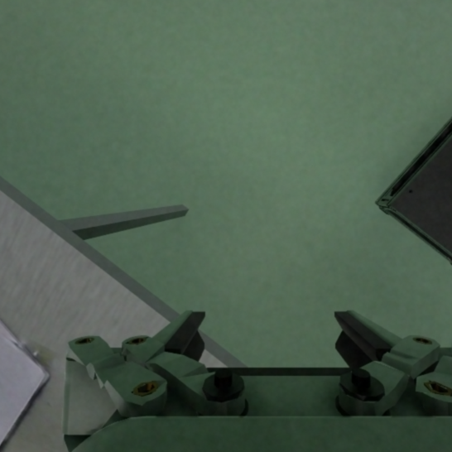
<question>Quick check: fingertips to pixel x=113, y=271, along the approach axis, how far (m)? A rough figure will do. Return JSON.</question>
<answer>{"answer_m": 0.25}</answer>
<question>what sideways move puts the gripper in line with pixel x=113, y=271 (m)? A rough figure will do. Return JSON. Positive means right.</question>
<answer>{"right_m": -0.25}</answer>
